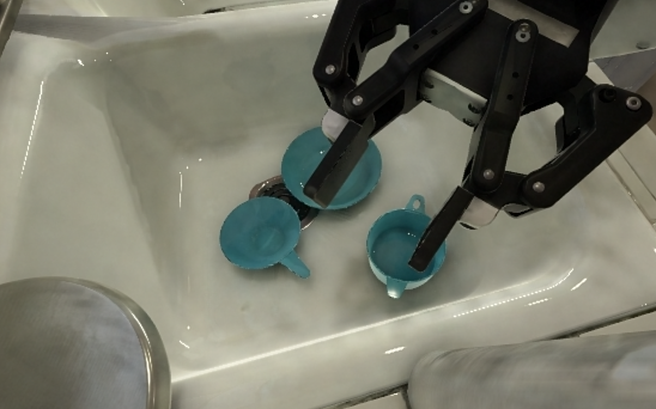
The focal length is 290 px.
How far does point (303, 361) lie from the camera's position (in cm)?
16.7

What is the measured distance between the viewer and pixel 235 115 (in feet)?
1.530

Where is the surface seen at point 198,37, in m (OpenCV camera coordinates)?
(-0.141, -0.191, 0.385)

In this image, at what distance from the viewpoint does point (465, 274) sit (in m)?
0.343

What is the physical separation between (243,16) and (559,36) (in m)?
0.368

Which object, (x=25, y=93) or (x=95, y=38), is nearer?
(x=25, y=93)

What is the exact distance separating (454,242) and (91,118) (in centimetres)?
43.7

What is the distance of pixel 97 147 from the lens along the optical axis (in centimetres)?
35.2

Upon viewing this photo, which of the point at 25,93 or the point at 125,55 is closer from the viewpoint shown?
the point at 25,93

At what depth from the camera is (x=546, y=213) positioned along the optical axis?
22.3 centimetres

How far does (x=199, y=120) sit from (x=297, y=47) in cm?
17.8

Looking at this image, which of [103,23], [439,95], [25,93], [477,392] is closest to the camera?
[477,392]

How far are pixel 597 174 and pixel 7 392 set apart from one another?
37.8 centimetres

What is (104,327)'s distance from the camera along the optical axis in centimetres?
16.8

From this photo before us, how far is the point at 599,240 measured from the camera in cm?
17.3

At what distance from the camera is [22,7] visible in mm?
384

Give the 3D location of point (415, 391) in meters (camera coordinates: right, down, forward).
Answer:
(0.043, 0.089, 0.125)

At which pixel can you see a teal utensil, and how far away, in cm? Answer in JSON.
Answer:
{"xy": [241, 240], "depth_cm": 40.7}
